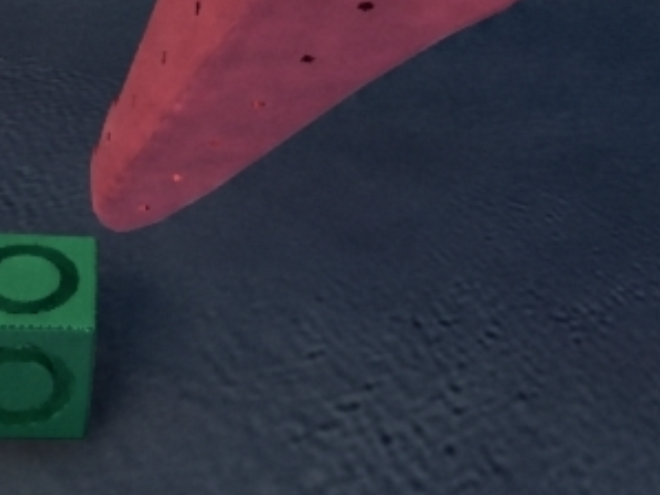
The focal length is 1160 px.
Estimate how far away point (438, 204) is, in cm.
24.9
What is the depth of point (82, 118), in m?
0.259
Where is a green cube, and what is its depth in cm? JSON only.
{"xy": [34, 306], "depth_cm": 17.2}
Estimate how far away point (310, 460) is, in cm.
18.4
